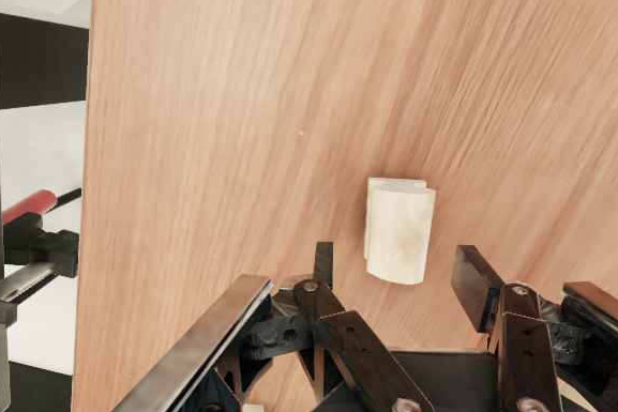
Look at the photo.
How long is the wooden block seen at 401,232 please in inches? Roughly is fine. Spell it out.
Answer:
two inches
